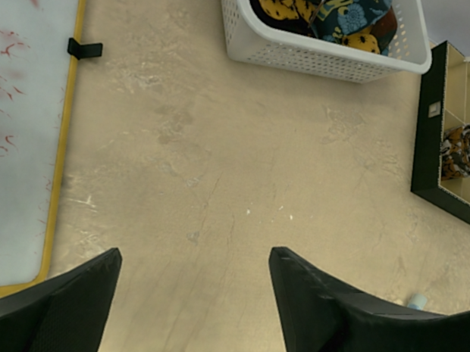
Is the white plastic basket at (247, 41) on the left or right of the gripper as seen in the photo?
right
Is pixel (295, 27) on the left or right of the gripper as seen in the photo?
right
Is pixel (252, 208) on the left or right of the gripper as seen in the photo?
right
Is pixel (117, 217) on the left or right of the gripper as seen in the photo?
left
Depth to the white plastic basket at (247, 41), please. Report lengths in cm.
roughly 36.3 cm
